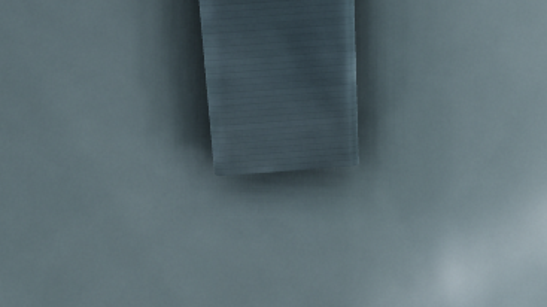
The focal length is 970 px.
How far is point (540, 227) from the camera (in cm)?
9.7
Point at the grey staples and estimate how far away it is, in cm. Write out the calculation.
Position in the image: (252, 79)
Opposite edges: (202, 39), (354, 33)
Apparent size = √((354 - 202)² + (39 - 33)²) = 152 px
Actual size ≈ 1.3 cm
Distance from the camera = focal length × actual size / apparent size = 970 × 1.3 / 152 = 8.3 cm
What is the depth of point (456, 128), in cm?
9.3
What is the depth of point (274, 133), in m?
0.085
